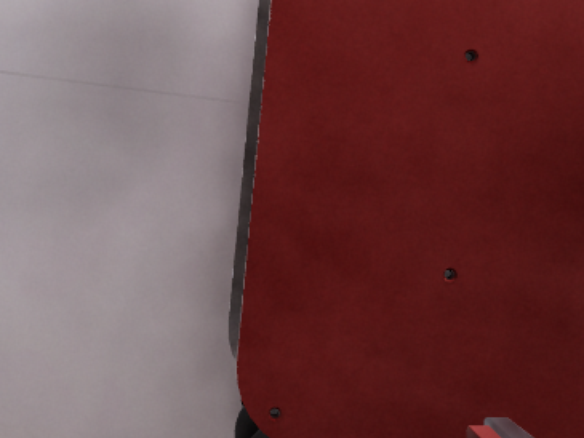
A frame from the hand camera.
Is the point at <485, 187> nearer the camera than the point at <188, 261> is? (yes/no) yes
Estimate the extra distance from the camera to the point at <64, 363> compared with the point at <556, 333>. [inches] around 11.2 inches
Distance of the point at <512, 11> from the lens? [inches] around 33.2 inches
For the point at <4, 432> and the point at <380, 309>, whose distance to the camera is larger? the point at <4, 432>
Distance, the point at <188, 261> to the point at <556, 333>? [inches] around 18.4 inches
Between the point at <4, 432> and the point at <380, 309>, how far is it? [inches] around 22.1 inches
